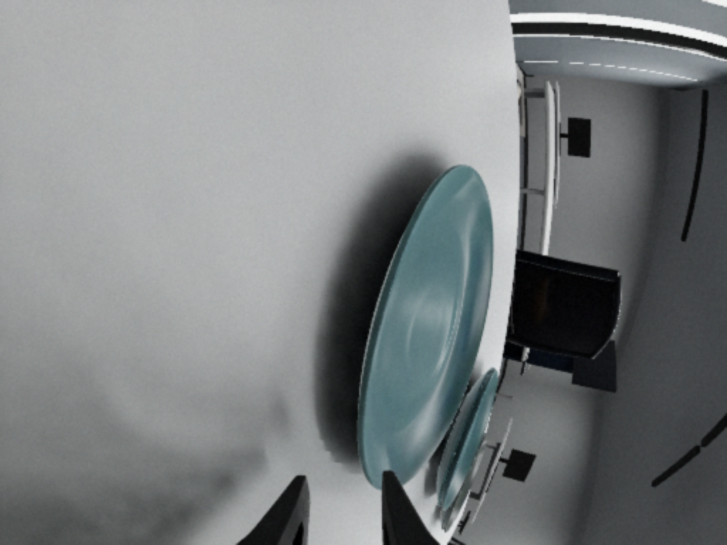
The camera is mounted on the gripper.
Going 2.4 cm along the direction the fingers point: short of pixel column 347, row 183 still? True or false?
true
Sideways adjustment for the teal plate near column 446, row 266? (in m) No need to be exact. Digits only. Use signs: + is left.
-0.06
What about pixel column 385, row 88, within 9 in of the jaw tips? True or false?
true
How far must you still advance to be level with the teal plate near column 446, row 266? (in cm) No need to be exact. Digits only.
12
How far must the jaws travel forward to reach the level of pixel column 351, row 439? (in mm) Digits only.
48
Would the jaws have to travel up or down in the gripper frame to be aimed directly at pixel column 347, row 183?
up
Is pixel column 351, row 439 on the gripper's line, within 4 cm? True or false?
true
